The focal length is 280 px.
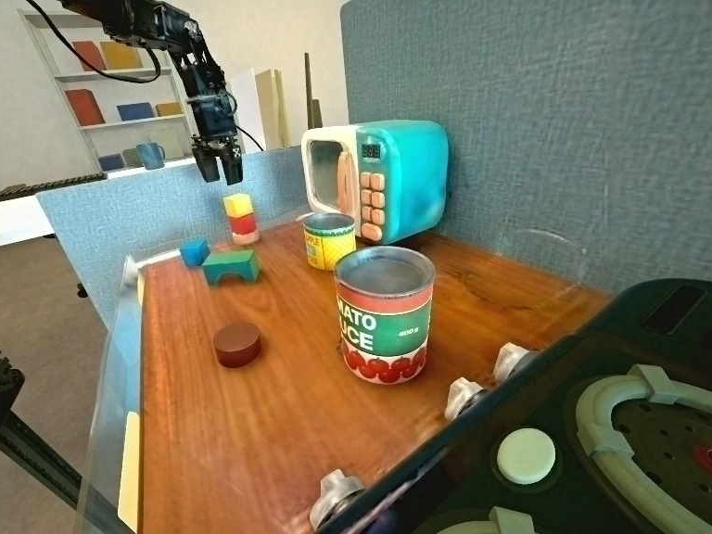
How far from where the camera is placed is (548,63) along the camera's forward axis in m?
0.280

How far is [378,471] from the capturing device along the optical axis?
163 millimetres

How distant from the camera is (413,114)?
40.8 centimetres

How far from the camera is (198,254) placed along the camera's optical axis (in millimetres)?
365

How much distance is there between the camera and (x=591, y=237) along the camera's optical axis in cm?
30.2

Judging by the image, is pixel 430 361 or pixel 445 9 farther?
pixel 445 9

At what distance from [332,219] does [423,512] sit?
316mm

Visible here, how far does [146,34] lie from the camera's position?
10.44 inches

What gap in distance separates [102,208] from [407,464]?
2.060 feet

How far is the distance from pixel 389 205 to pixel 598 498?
28.1 centimetres

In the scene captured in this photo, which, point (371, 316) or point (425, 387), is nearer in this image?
point (371, 316)

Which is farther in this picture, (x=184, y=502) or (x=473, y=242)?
(x=473, y=242)

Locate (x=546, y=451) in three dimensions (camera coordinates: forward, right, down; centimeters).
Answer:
(13.5, 7.8, 7.9)

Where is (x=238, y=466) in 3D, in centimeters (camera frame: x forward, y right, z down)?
(16.0, -7.4, 12.2)

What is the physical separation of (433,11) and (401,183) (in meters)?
0.197

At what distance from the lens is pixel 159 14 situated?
26.6cm

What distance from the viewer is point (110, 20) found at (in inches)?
9.07
